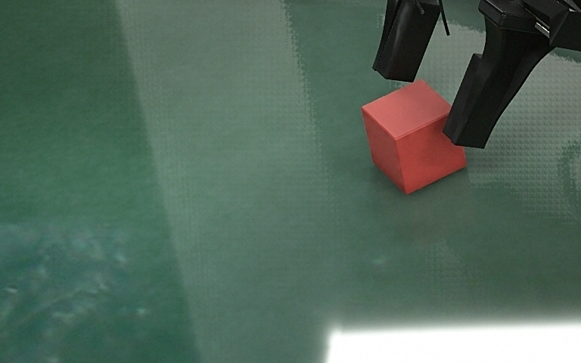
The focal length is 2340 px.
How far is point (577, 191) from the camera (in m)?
1.128
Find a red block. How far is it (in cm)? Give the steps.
Position in the image: (402, 159)
Endpoints: (392, 92), (434, 181)
Span in the image = sqrt((434 - 392)^2 + (181 - 92)^2) = 98 px
Actual span ≈ 4.9 cm
Distance = focal length * actual span / span in the image = 2340 * 4.9 / 98 = 117.0 cm
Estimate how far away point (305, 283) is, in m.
1.114
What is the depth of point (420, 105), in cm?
114.7
